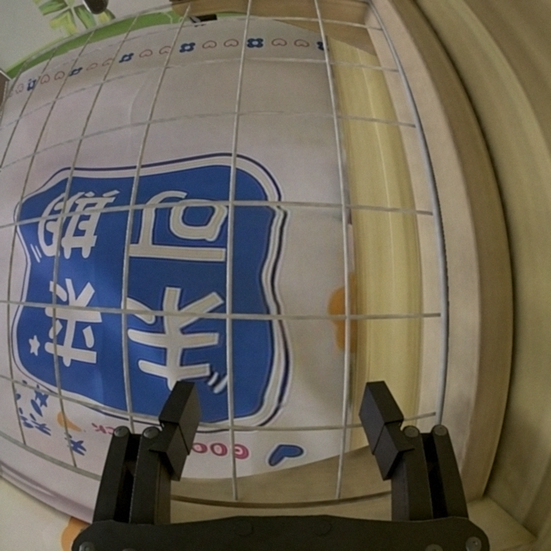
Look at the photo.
point (x=421, y=44) camera range: 10.0 cm
lens-to-white wire grid panel located at (x=445, y=311) distance: 10.8 cm
camera-to-point (x=458, y=344) distance: 9.6 cm
far object point (x=432, y=11) vs point (x=541, y=308): point (x=432, y=11)
deeper object, point (x=482, y=461) vs point (x=428, y=368): point (x=428, y=368)
viewer distance to point (x=436, y=196): 11.4 cm
